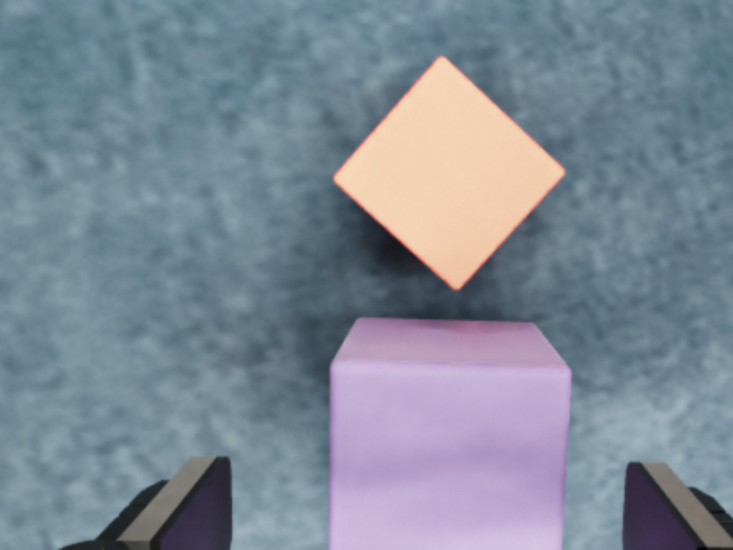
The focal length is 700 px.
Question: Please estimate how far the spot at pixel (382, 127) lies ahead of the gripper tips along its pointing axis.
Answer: 0.014 m

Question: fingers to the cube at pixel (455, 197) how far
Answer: 0.064 m

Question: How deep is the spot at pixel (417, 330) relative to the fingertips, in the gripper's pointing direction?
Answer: 0.031 m

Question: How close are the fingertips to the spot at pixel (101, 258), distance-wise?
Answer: 0.112 m

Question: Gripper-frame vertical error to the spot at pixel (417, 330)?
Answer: up 0.029 m

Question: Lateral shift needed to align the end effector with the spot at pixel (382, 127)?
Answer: left 0.010 m

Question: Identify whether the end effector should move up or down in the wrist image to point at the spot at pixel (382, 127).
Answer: up

